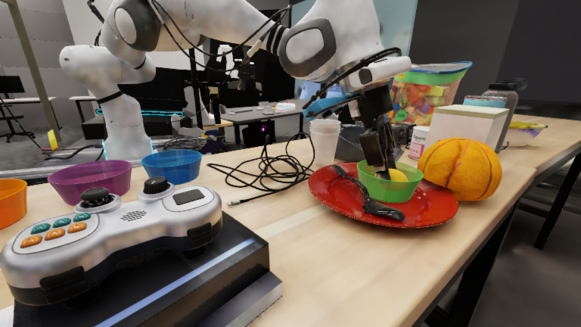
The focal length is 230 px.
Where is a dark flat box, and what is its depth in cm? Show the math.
Location: (257, 298)
Edge pixels: (233, 297), (251, 321)
Size in the image = sqrt((251 - 233)^2 + (321 - 297)^2) = 30 px
Physical size: about 2.8 cm
Distance from the camera = focal length * physical size / size in the image = 230 * 2.8 / 30 = 21.5 cm
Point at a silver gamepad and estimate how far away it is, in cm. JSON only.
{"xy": [166, 220], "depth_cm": 18.6}
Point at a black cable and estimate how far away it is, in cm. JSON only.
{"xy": [295, 167], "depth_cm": 54.5}
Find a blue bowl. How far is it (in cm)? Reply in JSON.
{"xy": [166, 163], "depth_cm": 54.8}
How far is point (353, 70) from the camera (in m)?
0.326
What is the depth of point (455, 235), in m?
0.343
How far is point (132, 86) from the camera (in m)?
1.191
